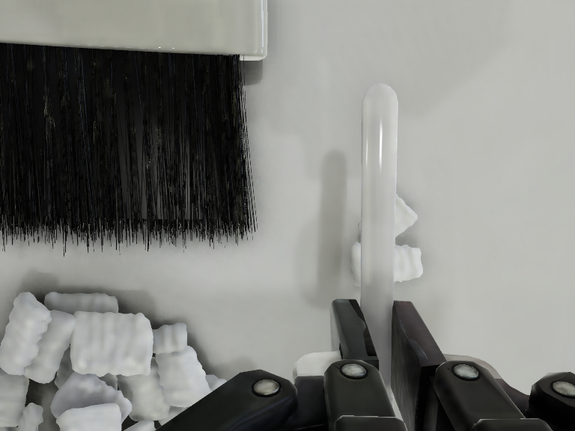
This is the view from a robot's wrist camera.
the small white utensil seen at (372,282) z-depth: 16.2 cm
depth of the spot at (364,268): 16.2 cm
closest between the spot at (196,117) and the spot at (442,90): the spot at (196,117)
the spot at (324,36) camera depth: 22.1 cm
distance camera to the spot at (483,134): 23.6 cm
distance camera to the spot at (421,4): 22.4 cm
